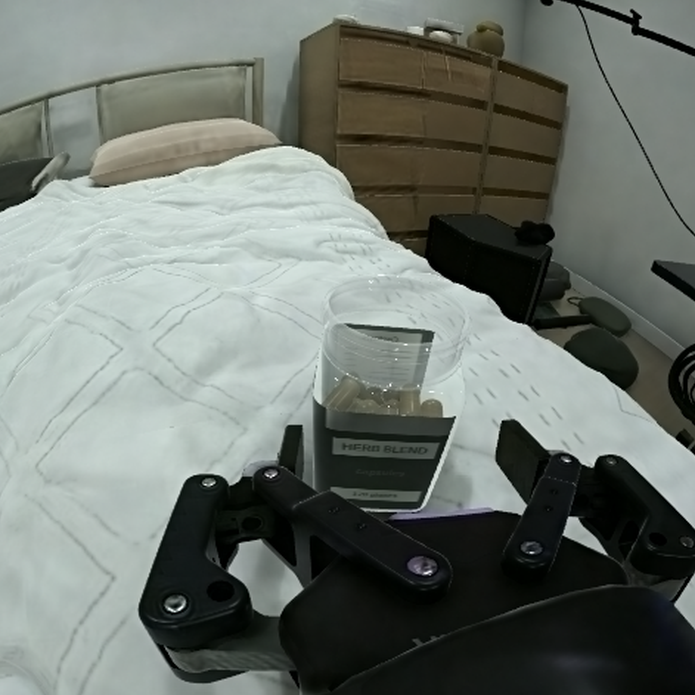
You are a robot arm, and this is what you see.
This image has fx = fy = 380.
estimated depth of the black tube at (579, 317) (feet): 5.5
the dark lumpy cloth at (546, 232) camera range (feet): 4.6
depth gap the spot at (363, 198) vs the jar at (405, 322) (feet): 4.5
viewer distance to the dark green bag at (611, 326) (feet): 5.3
